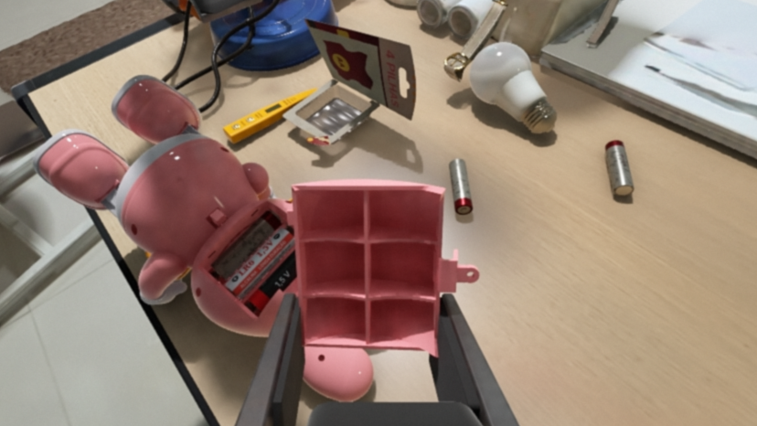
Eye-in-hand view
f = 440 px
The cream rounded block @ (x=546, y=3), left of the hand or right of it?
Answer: Confirmed: right.
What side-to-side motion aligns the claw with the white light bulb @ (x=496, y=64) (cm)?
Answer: 12.0 cm right, more or less.
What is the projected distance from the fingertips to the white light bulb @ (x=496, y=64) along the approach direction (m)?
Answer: 0.269 m in the pointing direction.
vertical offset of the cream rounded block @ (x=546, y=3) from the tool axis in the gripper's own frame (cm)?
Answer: Go 13.7 cm up.
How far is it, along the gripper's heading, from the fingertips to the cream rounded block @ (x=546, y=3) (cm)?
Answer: 33.9 cm more.
